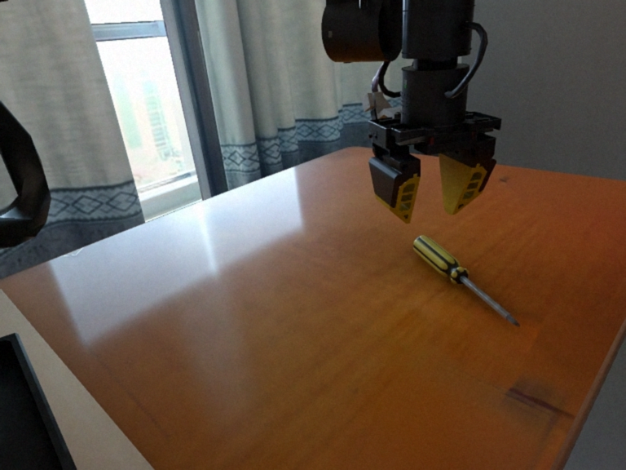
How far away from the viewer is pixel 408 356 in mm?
343

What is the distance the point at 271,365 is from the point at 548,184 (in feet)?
1.737

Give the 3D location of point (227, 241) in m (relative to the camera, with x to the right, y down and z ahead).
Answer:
(-0.115, 0.009, 0.575)

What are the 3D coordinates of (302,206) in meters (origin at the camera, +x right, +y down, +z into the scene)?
(-0.016, -0.045, 0.666)

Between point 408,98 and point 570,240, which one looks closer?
point 408,98

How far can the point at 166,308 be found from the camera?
1.462 feet

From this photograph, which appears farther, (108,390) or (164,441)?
(108,390)

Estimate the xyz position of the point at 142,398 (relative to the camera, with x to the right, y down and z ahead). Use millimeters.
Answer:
(-133, 127, 334)

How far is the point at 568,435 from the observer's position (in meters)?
0.267

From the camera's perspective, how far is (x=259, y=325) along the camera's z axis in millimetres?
401

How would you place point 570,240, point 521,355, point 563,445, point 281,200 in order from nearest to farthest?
point 563,445 → point 521,355 → point 570,240 → point 281,200

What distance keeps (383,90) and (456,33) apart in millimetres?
101

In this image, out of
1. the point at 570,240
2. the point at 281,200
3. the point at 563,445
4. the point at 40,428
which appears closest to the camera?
the point at 40,428

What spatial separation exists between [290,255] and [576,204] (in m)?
0.391

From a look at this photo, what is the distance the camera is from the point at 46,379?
0.313 metres

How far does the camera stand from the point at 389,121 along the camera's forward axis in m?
0.407

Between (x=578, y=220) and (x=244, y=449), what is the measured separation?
47.6cm

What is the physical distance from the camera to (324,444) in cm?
28.0

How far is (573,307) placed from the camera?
379 mm

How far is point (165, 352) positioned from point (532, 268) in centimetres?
36.9

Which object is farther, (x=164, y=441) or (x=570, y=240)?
(x=570, y=240)

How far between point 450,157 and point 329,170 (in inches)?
16.34

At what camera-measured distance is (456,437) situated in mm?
273
